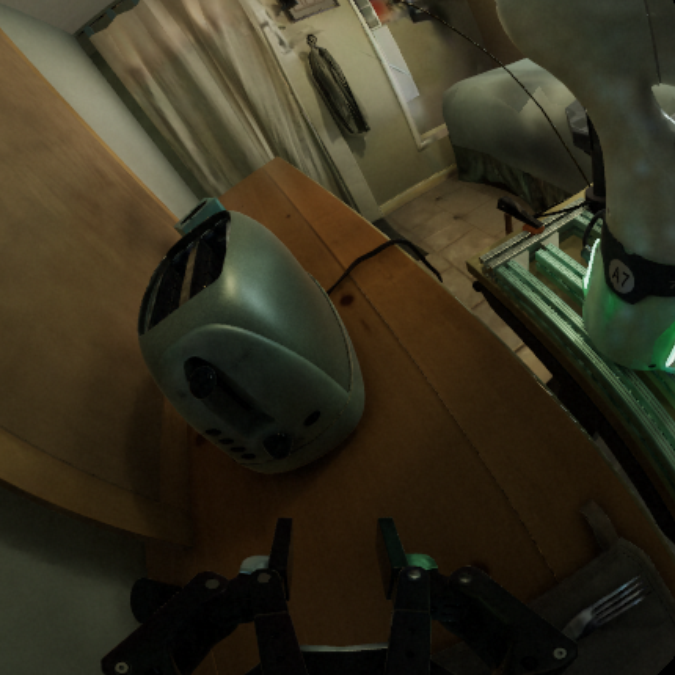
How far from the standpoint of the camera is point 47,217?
34.8 centimetres

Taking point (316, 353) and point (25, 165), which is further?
point (25, 165)

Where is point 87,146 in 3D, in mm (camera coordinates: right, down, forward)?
(-624, -477, 558)

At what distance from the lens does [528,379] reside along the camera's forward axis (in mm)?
254

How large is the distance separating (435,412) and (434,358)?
5.8 cm

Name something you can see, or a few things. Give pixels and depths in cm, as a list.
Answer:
- toaster (229, 299): 21.6 cm

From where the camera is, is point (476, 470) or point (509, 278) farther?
point (509, 278)

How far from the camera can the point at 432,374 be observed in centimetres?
30.6

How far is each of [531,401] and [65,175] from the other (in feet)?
2.650

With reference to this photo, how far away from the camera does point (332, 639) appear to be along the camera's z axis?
0.187m

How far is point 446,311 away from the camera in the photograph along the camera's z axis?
1.125 ft

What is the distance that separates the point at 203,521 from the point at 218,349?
24.1cm

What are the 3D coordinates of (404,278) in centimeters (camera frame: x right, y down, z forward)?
(8.4, -7.4, 40.6)

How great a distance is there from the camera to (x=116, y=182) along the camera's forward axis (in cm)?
62.9

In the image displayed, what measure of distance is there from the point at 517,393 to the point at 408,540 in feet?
0.496

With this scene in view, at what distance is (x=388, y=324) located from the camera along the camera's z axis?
1.221 ft

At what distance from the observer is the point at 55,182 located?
39.4cm

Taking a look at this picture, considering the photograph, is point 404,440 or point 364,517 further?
point 404,440
